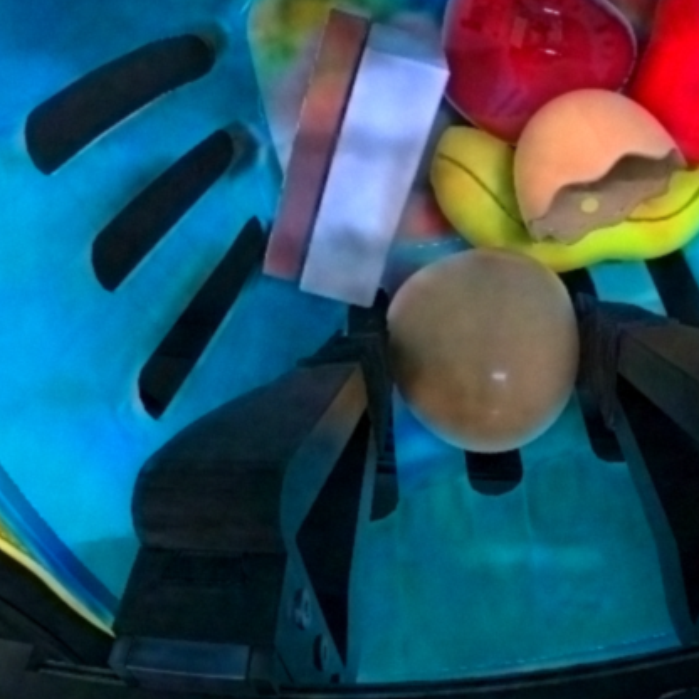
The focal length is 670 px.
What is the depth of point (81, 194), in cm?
12.2
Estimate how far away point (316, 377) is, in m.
0.111
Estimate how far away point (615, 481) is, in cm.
15.4
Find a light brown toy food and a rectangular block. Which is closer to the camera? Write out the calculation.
Light brown toy food: at (452, 353), depth ≈ 12.3 cm
Rectangular block: at (291, 232), depth ≈ 17.8 cm
Compare the depths: 12.3 < 17.8
Closer: light brown toy food
